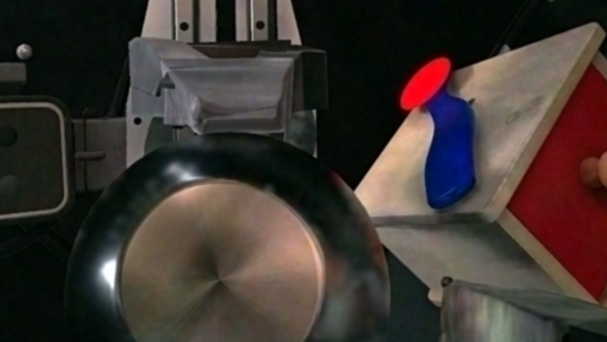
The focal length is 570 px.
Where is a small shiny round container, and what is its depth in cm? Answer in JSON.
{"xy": [279, 318], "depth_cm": 7.0}
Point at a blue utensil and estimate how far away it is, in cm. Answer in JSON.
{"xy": [458, 136], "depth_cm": 33.3}
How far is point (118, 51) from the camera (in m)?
0.51
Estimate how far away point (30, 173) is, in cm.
21.2
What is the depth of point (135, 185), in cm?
8.0
